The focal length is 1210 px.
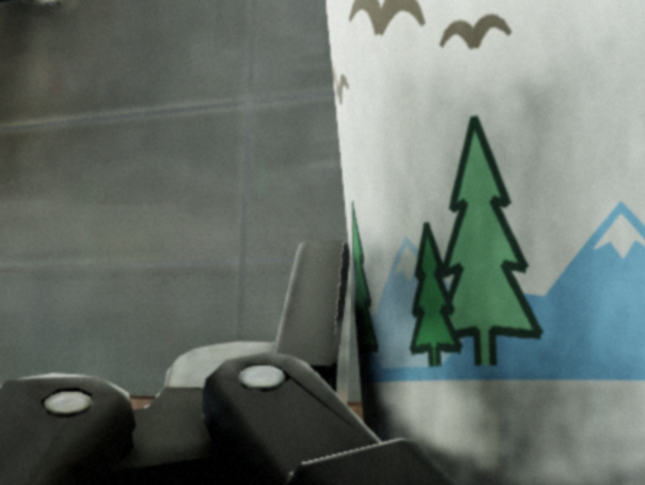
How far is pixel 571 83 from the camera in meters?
0.12

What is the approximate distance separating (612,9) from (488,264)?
2.9 centimetres

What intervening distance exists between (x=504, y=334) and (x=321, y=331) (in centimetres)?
2.4

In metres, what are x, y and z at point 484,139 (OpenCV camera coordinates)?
(0.017, -0.011, 0.127)

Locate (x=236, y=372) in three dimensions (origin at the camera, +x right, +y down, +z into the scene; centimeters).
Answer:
(-0.9, 1.3, 12.4)

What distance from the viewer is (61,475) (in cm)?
10.9

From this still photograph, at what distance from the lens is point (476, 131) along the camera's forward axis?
0.13 meters

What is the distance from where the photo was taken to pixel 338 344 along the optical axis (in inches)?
5.35

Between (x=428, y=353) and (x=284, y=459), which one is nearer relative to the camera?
(x=284, y=459)

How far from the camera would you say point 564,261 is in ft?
0.40

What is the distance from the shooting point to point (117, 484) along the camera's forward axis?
117mm

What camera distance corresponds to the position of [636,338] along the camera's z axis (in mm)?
120

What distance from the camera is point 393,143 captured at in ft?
0.45

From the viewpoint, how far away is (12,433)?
11.3cm

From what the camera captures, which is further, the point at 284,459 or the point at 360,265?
the point at 360,265

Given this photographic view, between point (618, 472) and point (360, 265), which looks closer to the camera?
point (618, 472)

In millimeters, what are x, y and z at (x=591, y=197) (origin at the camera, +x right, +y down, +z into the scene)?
(27, -5, 122)

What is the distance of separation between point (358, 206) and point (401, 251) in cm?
1.2

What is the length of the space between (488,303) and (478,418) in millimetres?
12

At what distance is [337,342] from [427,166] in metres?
0.02
